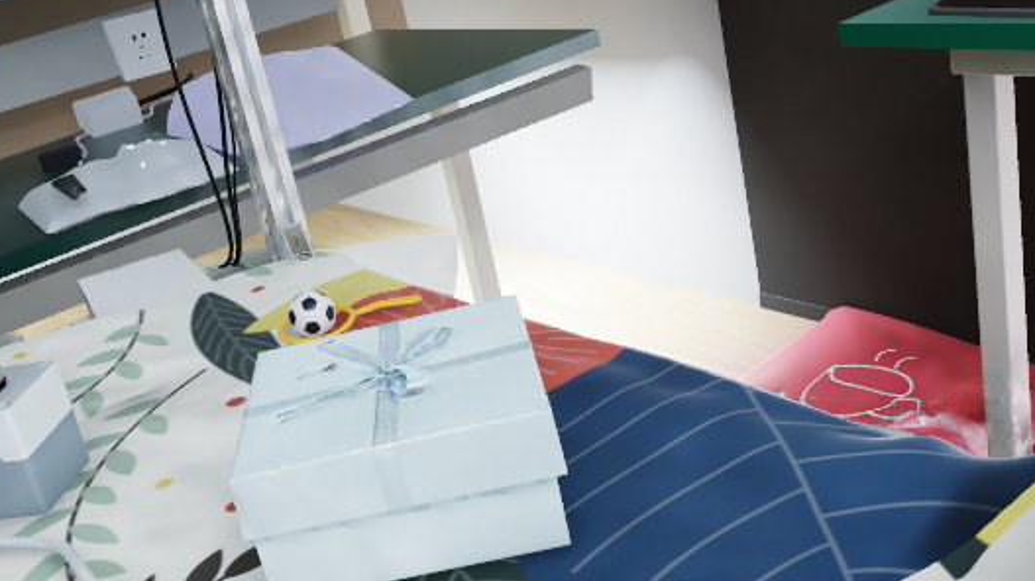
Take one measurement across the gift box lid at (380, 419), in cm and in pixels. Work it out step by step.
Real span ≈ 14.8 cm
Opposite edges: (235, 452), (541, 383)
Span in the image = √((541 − 235)² + (452 − 383)²) = 314 px
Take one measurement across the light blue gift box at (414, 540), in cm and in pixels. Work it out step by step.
Real span ≈ 14.3 cm
Opposite edges: (265, 571), (563, 510)
Span in the image = √((563 − 265)² + (571 − 510)²) = 304 px
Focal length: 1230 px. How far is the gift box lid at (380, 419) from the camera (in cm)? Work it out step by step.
Distance from the camera = focal length × real span / span in the image = 1230 × 14.8 / 314 = 58.0 cm
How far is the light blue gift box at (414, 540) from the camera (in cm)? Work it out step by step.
Distance from the camera = focal length × real span / span in the image = 1230 × 14.3 / 304 = 57.9 cm
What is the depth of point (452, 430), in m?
0.551
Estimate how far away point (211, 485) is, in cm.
72.2
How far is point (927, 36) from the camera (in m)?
1.237
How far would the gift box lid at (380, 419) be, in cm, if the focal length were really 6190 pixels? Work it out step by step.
Distance from the camera = focal length × real span / span in the image = 6190 × 14.8 / 314 = 291.8 cm
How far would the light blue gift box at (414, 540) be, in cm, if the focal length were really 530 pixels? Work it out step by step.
Distance from the camera = focal length × real span / span in the image = 530 × 14.3 / 304 = 24.9 cm
